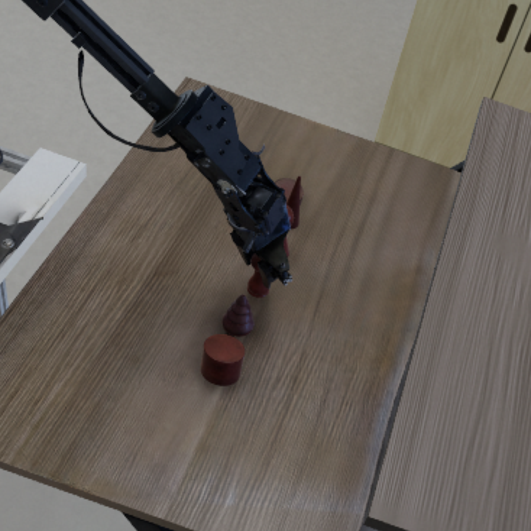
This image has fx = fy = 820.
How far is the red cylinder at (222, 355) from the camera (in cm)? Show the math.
Actual span ≈ 5.4 cm
Edges: (218, 386), (226, 334)
Span in the image = √((226 − 218)² + (386 − 334)²) = 53 px
Depth = focal length × actual span ÷ span in the image = 820 × 5.4 ÷ 53 = 83.5 cm
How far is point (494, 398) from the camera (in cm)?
74.2
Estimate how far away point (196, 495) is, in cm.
75.3
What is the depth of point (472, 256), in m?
0.860
